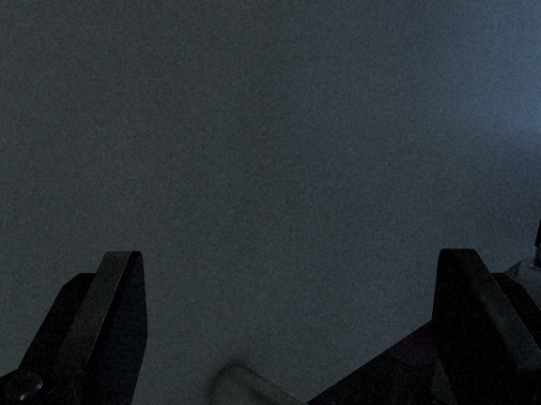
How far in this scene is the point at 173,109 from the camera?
669mm

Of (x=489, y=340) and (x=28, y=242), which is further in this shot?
(x=28, y=242)

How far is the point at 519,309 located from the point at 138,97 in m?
0.56

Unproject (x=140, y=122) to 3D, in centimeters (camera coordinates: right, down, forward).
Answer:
(-13.0, -8.1, 64.3)

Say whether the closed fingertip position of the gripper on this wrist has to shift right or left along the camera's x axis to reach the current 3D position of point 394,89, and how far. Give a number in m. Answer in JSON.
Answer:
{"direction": "right", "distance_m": 0.185}

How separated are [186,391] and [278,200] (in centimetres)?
27.2

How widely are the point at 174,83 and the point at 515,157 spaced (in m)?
1.00

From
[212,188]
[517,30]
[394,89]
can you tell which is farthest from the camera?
[517,30]

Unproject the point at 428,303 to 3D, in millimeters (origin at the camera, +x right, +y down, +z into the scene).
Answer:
(321, 205, 1304)

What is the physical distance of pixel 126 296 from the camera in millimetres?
110

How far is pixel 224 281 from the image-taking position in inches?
31.92

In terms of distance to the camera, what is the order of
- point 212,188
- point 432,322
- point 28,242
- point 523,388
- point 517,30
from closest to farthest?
1. point 523,388
2. point 432,322
3. point 28,242
4. point 212,188
5. point 517,30

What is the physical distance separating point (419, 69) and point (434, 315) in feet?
3.07

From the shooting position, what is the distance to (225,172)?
2.478 ft

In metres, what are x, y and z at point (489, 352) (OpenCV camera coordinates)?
(0.034, 0.023, 0.099)

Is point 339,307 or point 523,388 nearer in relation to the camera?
point 523,388

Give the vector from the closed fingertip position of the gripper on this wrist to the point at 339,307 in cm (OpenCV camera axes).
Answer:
(10.7, 15.6, 90.9)

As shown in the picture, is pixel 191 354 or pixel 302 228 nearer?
pixel 191 354

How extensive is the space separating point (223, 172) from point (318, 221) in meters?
0.23

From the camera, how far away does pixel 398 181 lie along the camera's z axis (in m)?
1.07

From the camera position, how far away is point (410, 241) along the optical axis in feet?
3.82

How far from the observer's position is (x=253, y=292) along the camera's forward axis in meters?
0.86

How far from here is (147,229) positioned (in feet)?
2.27

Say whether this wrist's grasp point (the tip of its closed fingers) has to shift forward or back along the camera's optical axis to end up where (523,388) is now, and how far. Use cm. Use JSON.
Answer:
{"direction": "back", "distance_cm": 4.0}

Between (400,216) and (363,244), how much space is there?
107mm

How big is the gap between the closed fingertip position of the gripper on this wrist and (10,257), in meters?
0.51

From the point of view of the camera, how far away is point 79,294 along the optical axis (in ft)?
0.38
